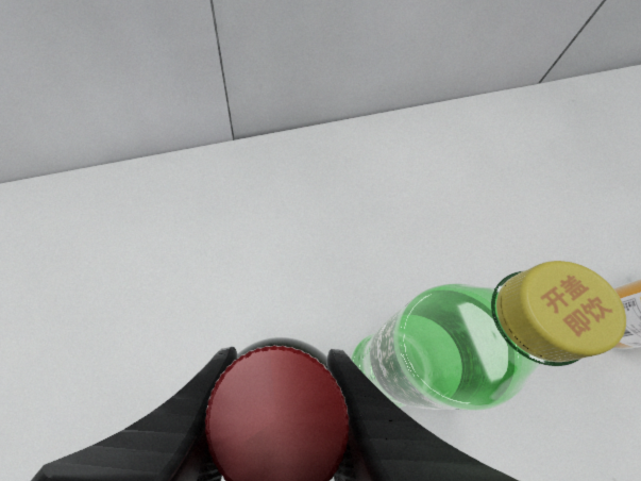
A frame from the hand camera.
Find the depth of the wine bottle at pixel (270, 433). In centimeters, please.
About 6.8 cm.
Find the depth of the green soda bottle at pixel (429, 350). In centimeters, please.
About 17.1 cm.
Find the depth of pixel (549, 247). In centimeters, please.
About 42.1 cm.
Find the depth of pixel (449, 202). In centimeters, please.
About 43.2 cm.
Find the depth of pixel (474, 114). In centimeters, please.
About 49.2 cm.
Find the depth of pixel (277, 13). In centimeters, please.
About 32.0 cm.
